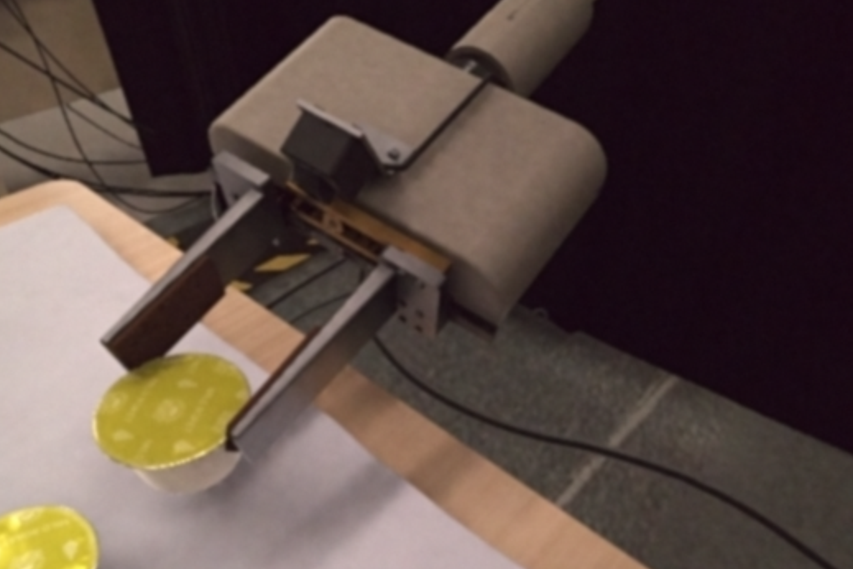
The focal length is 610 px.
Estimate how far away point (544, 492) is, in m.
1.002
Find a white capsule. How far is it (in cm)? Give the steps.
Pixel: (176, 405)
Endpoints: (139, 475), (217, 357)
Size in the image = √((217 − 139)² + (475 − 357)²) = 141 px
Physical size ≈ 5.0 cm
Distance = focal length × physical size ÷ size in the image = 610 × 5.0 ÷ 141 = 21.6 cm
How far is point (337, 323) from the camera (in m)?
0.213
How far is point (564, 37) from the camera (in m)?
0.298
